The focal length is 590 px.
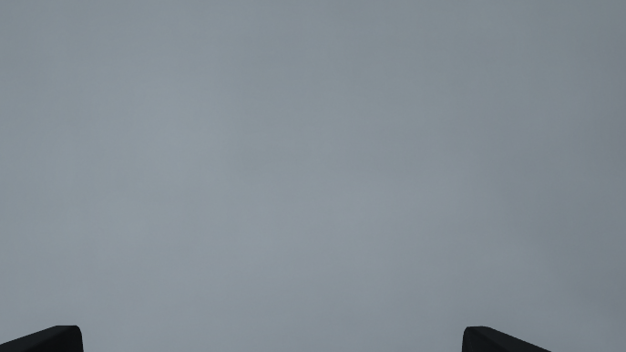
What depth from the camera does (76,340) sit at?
6.9 centimetres

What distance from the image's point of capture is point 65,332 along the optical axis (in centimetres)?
6.6

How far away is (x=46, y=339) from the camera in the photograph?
0.201 feet

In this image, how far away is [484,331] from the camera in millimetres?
67

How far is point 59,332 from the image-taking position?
6.5 cm

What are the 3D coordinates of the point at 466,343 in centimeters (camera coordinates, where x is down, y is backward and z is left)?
(2.0, -7.1, -1.8)

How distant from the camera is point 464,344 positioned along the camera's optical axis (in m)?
0.072

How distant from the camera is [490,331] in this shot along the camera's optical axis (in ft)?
0.221

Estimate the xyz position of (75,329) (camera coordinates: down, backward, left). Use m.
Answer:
(0.018, -0.069, 0.028)

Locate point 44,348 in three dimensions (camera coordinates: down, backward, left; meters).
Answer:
(0.018, -0.060, 0.028)

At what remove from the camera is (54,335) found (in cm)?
6.4

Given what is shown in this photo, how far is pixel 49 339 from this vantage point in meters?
0.062
